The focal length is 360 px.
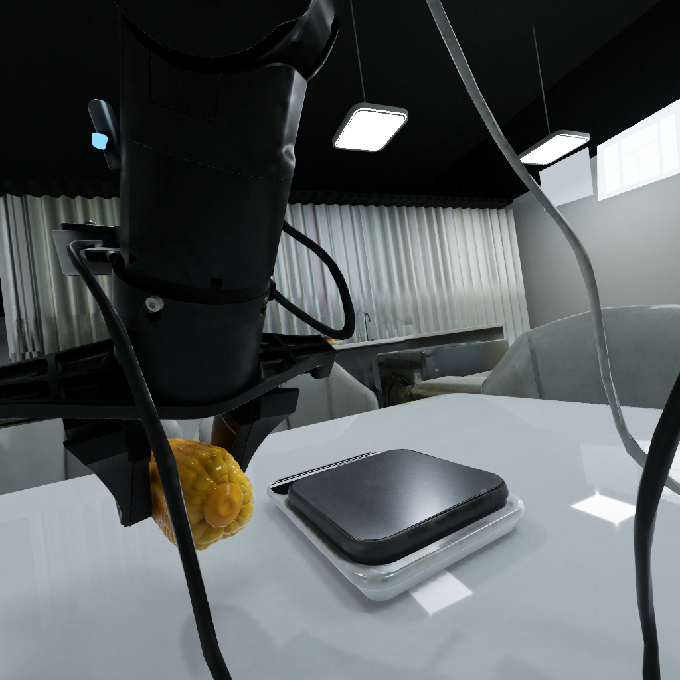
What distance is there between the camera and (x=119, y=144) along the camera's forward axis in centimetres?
11.3

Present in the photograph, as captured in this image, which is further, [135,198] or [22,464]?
[22,464]

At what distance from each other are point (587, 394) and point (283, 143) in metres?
0.912

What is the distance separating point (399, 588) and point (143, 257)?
21.6 cm

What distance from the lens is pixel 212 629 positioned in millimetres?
82

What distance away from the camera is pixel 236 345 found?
142mm

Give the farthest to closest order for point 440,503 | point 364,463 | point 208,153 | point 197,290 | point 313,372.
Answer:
point 364,463 → point 440,503 → point 313,372 → point 197,290 → point 208,153

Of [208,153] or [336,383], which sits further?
[336,383]

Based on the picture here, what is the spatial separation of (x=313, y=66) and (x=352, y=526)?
0.241m

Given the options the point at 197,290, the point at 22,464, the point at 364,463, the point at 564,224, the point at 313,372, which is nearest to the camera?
the point at 197,290

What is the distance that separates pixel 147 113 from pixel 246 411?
137 mm

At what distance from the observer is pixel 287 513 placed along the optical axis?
300 mm

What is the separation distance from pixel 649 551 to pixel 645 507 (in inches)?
0.62

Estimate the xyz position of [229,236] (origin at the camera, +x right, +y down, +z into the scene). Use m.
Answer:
(-0.036, -0.033, 0.116)

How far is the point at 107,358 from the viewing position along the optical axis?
0.157m

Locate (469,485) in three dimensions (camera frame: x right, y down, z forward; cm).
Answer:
(9.5, 10.7, 26.4)

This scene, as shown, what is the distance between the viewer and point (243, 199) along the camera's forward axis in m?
0.112

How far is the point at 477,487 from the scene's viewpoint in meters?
0.260

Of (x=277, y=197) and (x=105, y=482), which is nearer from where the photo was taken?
(x=277, y=197)

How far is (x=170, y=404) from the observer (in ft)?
0.461

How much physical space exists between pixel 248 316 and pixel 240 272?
20mm

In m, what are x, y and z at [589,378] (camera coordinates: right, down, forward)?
(0.564, 0.088, 0.811)

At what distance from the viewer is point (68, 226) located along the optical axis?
17.1 cm
